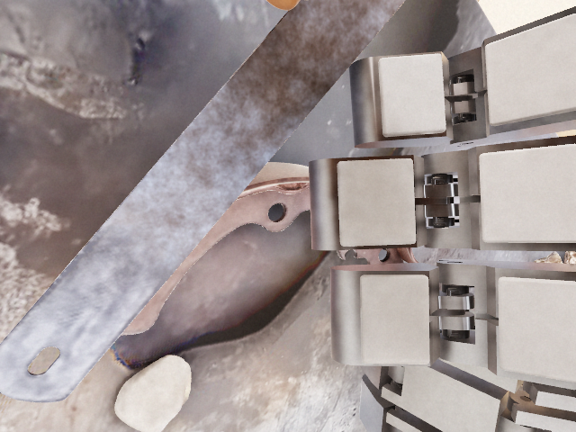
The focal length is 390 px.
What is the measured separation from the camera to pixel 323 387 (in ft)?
0.997

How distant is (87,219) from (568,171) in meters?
0.191

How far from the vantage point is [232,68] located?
20.0 cm

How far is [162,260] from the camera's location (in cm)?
12.7

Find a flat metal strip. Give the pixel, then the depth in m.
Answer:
(60,322), 0.119 m

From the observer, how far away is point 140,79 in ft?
0.598

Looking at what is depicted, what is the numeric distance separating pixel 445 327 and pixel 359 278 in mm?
33

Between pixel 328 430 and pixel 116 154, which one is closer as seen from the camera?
pixel 116 154

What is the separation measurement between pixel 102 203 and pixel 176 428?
0.155 metres

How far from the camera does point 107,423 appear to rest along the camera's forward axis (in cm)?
22.6

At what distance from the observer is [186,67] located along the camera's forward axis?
0.190 metres

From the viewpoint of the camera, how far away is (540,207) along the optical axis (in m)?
0.107

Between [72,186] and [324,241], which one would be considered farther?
[72,186]

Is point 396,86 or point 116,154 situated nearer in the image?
point 396,86

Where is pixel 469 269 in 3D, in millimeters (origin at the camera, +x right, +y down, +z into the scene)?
(56, 17, 123)

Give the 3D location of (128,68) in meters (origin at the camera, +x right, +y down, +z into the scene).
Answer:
(-0.072, -0.067, 0.179)

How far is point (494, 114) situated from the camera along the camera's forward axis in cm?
12.5

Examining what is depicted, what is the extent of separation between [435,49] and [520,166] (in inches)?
7.03
